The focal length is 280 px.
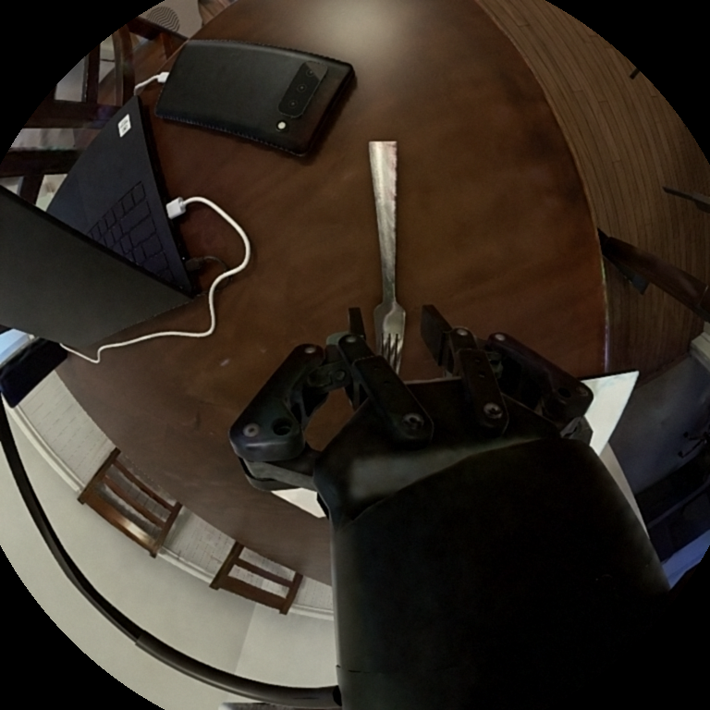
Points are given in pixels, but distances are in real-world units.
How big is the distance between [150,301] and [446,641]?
294 mm

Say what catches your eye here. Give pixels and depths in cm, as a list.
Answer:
- black rectangular slab (299, 99): 12.9 cm
- metal utensil (383, 170): 16.2 cm
- white cable (247, 241): 19.7 cm
- laptop (95, 228): 19.2 cm
- chair (93, 502): 65.8 cm

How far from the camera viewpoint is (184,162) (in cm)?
16.9

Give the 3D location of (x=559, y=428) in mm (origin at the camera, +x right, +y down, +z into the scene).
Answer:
(75, 27, 80)

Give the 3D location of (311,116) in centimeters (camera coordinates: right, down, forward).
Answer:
(-3.0, -16.1, 13.8)

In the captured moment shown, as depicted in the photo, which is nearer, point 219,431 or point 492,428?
point 492,428

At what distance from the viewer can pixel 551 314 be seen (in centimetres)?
20.0

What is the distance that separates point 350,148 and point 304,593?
170.4 cm

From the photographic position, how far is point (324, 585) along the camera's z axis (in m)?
1.082

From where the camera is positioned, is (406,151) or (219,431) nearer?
(406,151)

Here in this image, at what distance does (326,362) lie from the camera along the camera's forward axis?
4.64 inches

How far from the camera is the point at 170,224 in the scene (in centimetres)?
19.1

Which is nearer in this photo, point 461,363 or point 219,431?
point 461,363

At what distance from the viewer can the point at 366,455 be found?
0.072 meters

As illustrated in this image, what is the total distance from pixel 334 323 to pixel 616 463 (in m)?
1.390

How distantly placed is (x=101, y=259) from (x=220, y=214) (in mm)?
106

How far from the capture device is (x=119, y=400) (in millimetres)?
385

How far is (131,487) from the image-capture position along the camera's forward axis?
88.1 cm
